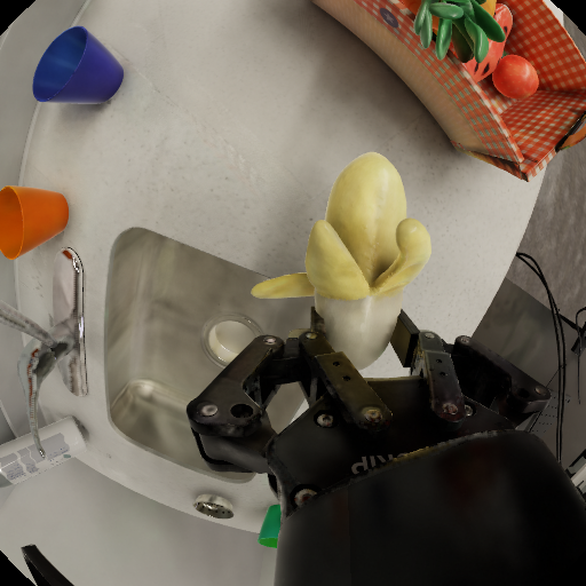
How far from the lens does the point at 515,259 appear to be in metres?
1.085

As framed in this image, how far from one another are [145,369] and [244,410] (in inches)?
19.94

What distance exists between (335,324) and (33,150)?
425 mm

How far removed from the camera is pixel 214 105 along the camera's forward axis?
0.642 feet

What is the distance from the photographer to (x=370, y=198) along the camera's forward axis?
12.2 cm

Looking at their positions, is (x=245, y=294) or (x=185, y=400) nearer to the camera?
(x=245, y=294)

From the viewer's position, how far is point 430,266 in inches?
9.45

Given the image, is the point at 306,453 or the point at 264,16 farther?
the point at 264,16

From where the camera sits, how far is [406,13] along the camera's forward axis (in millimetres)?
85

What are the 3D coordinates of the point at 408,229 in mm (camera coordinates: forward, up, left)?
(91, 23, -43)

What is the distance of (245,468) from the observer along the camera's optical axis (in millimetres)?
73

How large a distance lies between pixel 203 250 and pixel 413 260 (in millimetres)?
196

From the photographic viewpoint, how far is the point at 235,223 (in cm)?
23.4

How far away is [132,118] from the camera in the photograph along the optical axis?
0.197 m

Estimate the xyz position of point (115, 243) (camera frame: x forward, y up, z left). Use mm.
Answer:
(246, 55, 195)

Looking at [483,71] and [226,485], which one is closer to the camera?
[483,71]

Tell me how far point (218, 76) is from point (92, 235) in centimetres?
21.5
